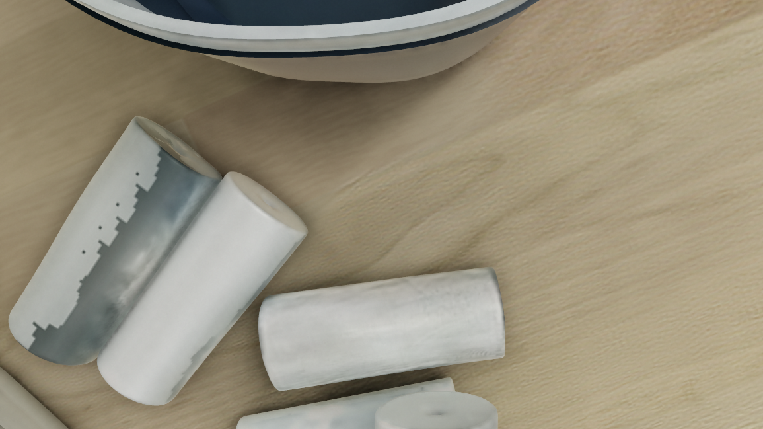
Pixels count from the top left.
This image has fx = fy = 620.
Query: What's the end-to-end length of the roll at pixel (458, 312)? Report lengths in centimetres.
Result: I'd guess 8.0 cm.
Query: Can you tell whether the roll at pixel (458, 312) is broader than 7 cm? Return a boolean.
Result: False
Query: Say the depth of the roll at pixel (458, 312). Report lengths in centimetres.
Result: 19.9 cm.
